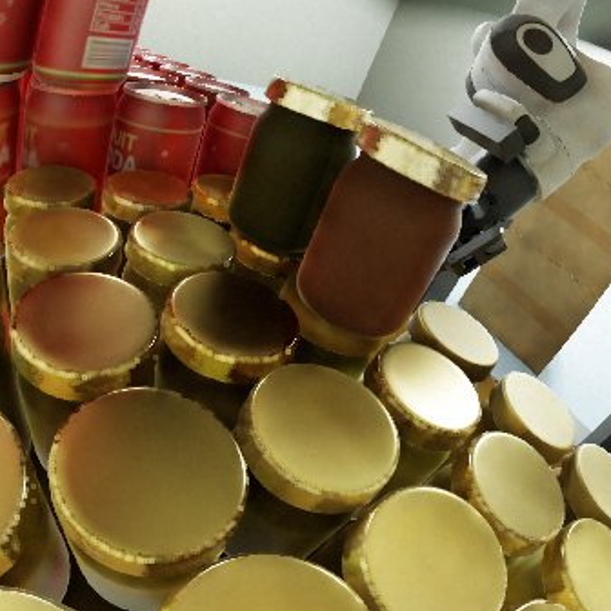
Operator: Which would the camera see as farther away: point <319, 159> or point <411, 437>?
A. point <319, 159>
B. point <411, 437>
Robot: A
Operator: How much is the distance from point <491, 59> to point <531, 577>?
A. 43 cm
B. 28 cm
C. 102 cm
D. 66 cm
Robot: A
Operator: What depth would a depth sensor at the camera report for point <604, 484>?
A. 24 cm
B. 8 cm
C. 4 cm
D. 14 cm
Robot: D
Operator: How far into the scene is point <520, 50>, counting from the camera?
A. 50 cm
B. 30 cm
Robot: B
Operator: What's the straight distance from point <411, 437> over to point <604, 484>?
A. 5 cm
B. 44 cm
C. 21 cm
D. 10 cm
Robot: D
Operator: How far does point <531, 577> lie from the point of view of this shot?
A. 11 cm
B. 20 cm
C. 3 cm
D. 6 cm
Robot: A
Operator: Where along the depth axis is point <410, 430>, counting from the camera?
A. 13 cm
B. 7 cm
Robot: A
